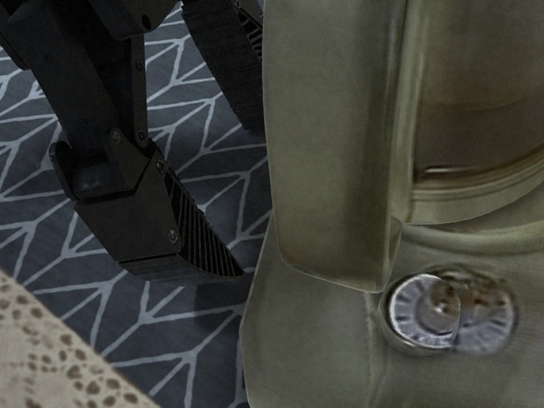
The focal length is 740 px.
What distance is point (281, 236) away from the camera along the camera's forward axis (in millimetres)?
224

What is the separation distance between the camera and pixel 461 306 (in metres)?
0.27

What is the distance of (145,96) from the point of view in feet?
0.86

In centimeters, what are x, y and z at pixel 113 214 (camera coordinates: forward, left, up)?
(25.6, 5.4, -0.4)

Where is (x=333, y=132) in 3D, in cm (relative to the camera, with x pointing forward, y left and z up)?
(18.5, -1.5, 1.8)

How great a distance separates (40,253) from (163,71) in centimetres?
14.1

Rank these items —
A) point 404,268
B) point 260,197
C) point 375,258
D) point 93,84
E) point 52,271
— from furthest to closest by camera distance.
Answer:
point 260,197 → point 52,271 → point 404,268 → point 93,84 → point 375,258

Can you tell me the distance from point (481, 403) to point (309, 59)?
0.441ft

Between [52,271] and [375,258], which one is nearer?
[375,258]

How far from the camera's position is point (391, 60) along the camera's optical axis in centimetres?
17.0

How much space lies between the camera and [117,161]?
243mm

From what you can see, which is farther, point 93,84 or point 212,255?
point 212,255

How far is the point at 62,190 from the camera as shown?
0.36m

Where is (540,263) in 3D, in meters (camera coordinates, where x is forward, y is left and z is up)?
(0.277, -0.102, -0.023)

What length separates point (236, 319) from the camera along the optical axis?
305 mm

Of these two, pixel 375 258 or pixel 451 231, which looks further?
pixel 451 231

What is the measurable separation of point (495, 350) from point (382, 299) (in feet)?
0.14

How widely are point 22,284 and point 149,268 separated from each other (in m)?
0.08

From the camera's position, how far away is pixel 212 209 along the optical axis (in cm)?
35.0

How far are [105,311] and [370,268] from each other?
13.8 cm

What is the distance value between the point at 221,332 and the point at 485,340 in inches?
4.14

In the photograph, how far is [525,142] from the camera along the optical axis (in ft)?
0.87

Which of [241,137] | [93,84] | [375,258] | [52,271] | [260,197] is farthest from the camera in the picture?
[241,137]
